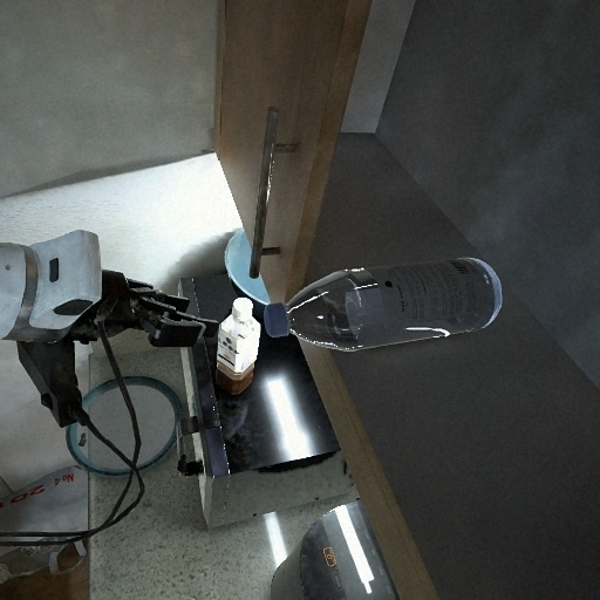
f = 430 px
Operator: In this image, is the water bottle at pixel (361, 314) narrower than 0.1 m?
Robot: Yep
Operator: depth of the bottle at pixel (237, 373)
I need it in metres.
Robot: 0.757 m
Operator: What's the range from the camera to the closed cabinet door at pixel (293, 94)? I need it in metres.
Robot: 0.414 m
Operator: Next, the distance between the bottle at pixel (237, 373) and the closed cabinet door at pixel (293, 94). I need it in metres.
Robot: 0.486 m
